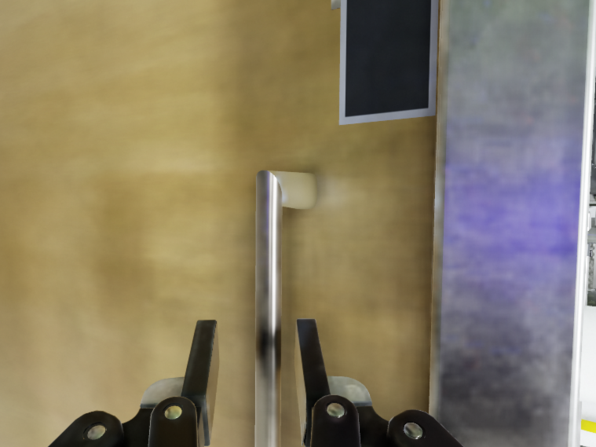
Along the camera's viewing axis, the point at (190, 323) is 208 millimetres out.
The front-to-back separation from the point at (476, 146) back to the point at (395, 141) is 38 millimetres.
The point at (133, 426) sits 108 millimetres from the camera.
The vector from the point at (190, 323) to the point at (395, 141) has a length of 129 millimetres.
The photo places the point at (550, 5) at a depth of 118 millimetres.
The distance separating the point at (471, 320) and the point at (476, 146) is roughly 50 millimetres.
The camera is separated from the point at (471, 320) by 127 millimetres.
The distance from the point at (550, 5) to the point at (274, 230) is 99 millimetres.
